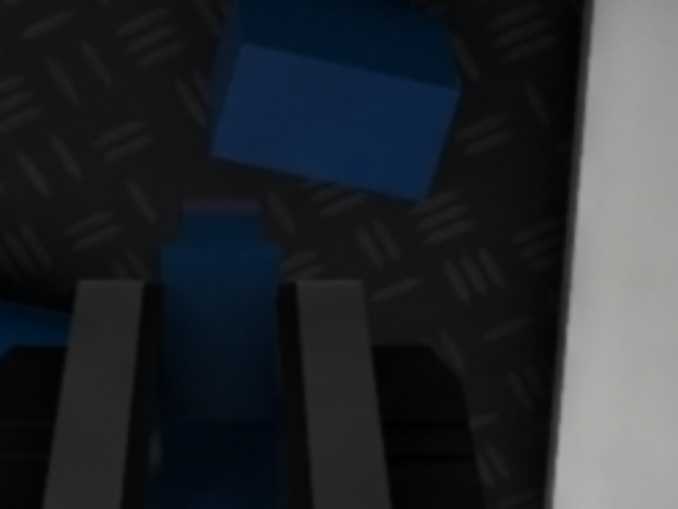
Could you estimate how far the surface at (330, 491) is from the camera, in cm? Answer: 13.7 centimetres
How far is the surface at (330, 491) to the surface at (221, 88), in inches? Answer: 2.8 inches
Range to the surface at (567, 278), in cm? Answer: 23.3 centimetres
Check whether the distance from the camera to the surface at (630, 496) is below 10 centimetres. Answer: nope
